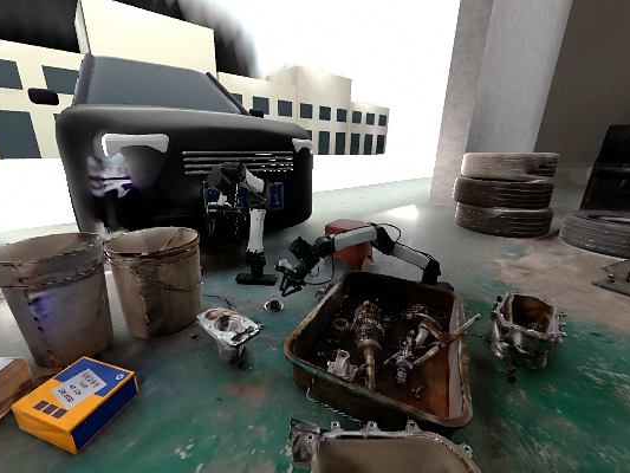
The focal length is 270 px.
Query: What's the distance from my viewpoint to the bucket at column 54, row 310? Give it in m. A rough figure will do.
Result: about 0.68 m
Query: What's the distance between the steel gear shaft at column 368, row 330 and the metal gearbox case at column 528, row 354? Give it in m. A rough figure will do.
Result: about 0.46 m
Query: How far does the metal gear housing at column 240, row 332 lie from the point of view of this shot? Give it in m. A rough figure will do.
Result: about 0.75 m
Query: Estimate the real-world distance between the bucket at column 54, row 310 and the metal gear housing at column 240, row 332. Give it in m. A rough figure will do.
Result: about 0.51 m
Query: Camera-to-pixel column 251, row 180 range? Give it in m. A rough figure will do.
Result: about 1.08 m
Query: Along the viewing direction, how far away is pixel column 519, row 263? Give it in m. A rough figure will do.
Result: about 1.64 m
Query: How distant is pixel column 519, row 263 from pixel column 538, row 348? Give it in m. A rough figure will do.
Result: about 0.98 m
